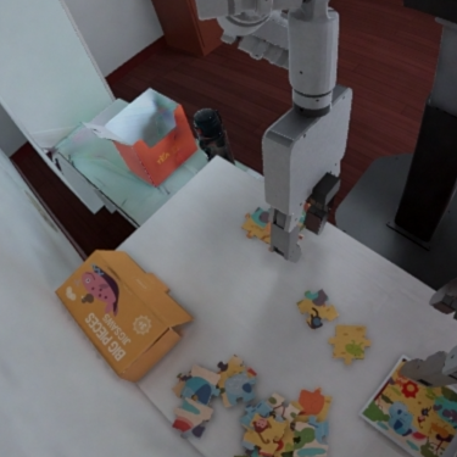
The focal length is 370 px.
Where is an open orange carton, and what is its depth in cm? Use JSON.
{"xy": [170, 138], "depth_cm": 112.8}
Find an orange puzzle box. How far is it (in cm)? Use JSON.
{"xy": [109, 317], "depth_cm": 60.3}
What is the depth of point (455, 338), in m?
0.485
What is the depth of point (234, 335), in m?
0.599
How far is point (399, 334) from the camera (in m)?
0.522
